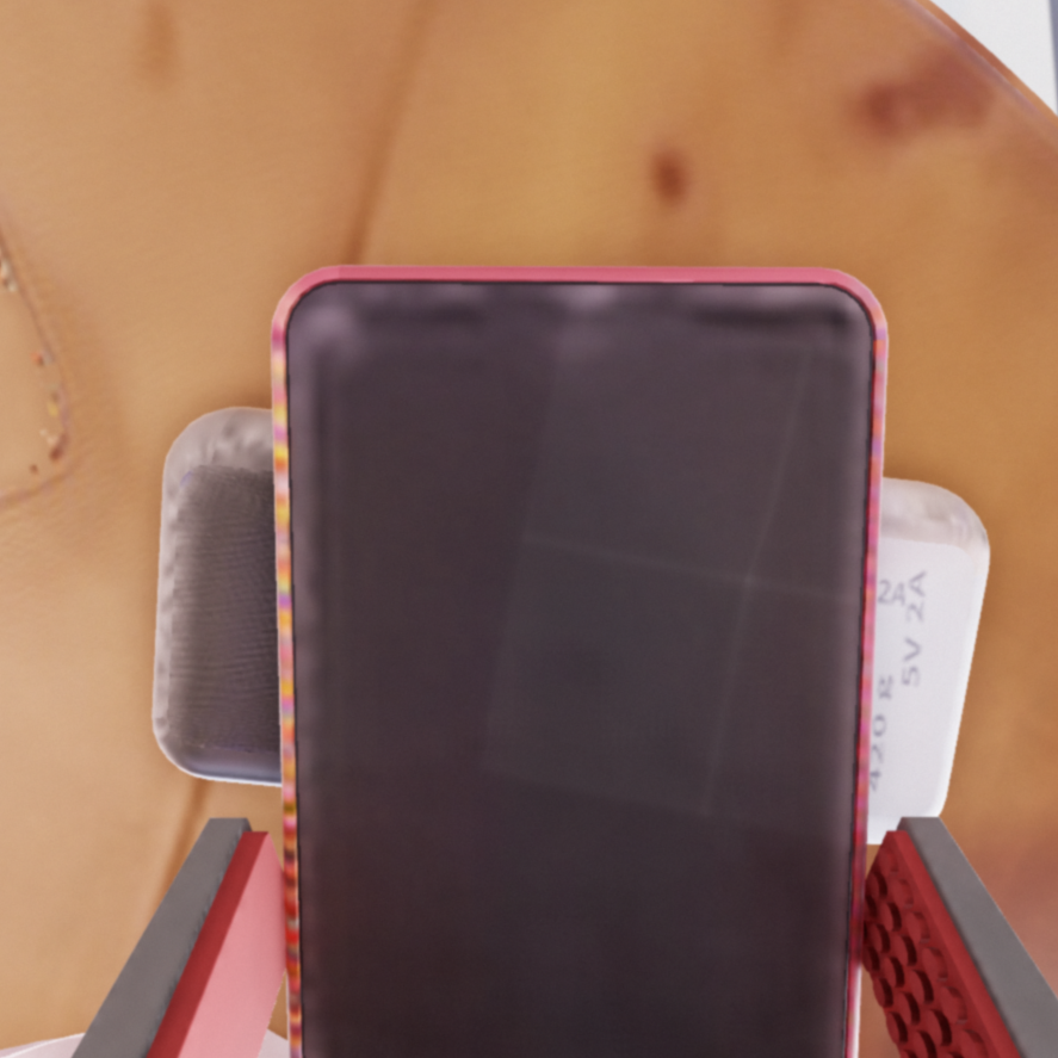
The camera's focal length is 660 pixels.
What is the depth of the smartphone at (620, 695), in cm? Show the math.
True size ≈ 7.7 cm
Opposite edges: (279, 695), (872, 695)
Apparent size = 872 − 279 = 593 px
Depth = focal length × true size / apparent size = 660 × 7.7 / 593 = 8.6 cm
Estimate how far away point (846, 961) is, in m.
0.09
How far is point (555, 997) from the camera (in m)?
0.09
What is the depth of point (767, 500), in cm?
8.3
